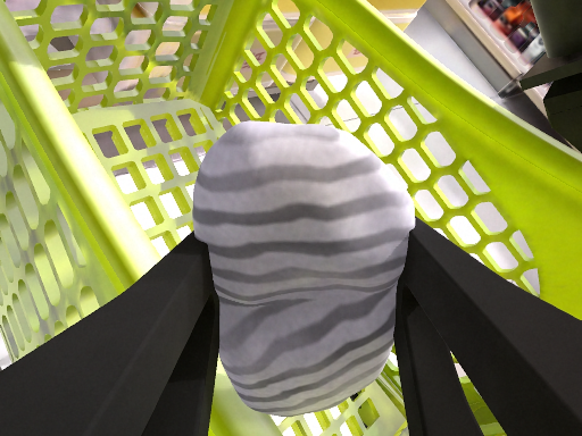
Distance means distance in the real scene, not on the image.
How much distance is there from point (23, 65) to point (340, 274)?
5.51 inches

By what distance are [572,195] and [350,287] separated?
27.6 centimetres

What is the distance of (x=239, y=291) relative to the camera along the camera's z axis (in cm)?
8.7

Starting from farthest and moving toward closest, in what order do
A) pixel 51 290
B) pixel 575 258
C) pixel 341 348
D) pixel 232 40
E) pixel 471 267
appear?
pixel 232 40 → pixel 575 258 → pixel 51 290 → pixel 341 348 → pixel 471 267

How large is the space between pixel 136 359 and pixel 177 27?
679mm

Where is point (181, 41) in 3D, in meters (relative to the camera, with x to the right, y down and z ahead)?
(-0.087, -0.140, 0.391)

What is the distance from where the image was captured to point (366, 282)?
8.6 cm

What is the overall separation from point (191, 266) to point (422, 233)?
0.04 meters

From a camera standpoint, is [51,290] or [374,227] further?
[51,290]

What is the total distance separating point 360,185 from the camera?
78mm

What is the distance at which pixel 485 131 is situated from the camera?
12.56 inches

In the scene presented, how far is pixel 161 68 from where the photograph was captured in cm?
71.3

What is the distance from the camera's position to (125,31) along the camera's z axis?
0.35m

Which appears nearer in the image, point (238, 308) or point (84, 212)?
point (238, 308)

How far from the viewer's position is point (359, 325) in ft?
0.30

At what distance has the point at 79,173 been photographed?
0.15 metres

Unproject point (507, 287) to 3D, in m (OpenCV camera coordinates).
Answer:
(0.027, 0.009, 0.061)
